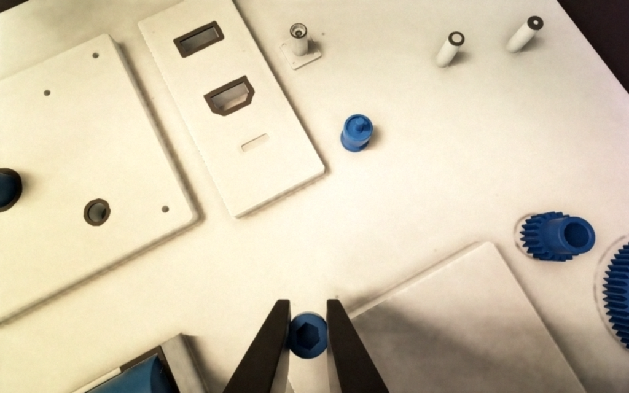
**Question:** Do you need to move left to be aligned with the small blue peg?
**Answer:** nope

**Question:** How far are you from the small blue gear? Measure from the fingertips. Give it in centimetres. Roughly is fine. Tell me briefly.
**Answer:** 11 cm, roughly.

